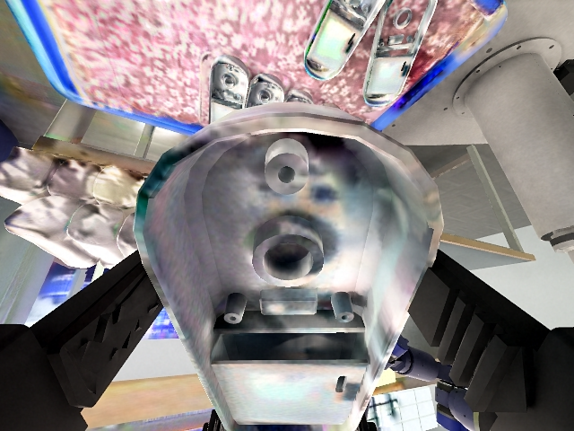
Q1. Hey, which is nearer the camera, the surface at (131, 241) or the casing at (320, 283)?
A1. casing at (320, 283)

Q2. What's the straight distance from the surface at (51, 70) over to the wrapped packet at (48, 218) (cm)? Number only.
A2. 24.9

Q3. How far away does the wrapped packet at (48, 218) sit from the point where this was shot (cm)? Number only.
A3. 33.7

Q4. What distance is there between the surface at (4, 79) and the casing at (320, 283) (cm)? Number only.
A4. 173.1

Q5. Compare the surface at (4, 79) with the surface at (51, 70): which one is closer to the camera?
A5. surface at (51, 70)

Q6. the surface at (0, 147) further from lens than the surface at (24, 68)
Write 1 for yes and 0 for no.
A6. 1

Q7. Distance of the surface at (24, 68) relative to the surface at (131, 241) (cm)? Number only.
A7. 127.7

